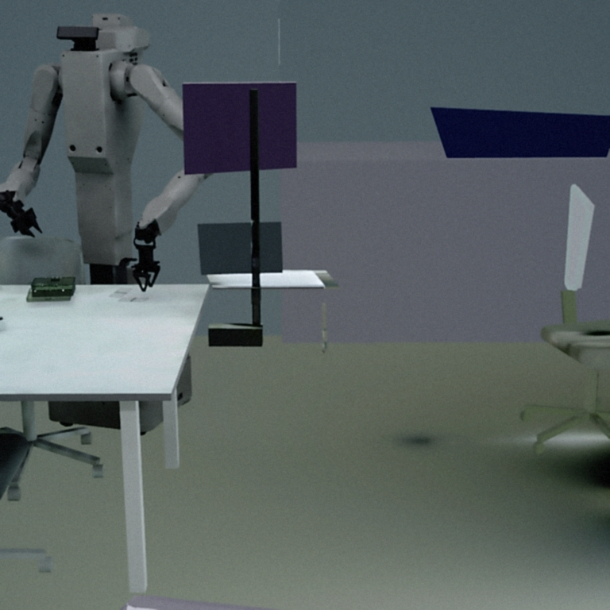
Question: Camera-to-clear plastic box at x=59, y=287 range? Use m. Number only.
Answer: 4.53

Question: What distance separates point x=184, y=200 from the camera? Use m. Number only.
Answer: 4.55

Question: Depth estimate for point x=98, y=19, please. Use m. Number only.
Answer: 4.88

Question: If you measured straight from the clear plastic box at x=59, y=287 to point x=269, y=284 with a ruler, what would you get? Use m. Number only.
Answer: 0.83

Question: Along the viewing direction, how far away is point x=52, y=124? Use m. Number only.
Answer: 4.98

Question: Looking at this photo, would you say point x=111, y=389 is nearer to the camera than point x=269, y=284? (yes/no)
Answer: Yes.

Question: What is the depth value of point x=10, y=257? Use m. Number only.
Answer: 4.81

